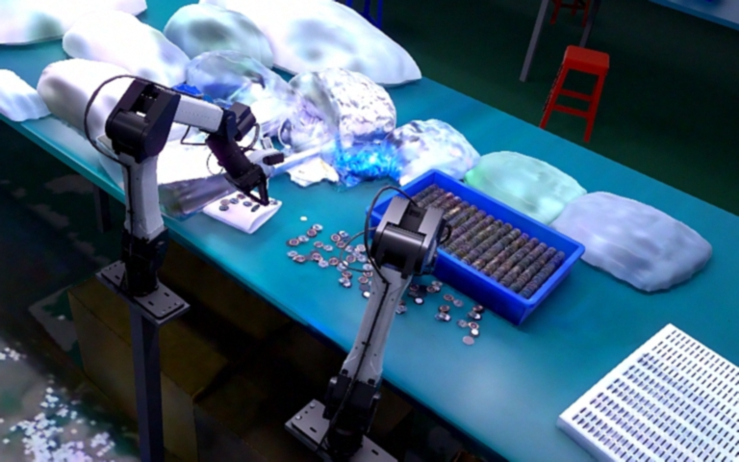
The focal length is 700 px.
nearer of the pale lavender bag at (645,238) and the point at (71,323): pale lavender bag at (645,238)
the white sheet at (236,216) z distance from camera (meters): 1.74
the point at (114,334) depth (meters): 1.98
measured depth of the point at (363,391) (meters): 1.16
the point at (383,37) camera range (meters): 2.45
